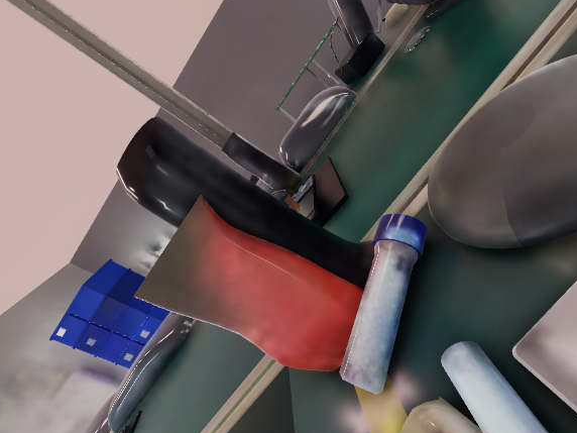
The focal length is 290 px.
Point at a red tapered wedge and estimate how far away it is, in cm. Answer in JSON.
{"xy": [309, 315], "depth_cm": 20.3}
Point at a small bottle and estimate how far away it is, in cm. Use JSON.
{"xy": [369, 322], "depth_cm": 17.5}
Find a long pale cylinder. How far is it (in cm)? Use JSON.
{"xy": [516, 422], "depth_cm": 10.0}
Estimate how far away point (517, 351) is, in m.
0.113
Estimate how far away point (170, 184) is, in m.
0.189
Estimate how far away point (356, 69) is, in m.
0.686
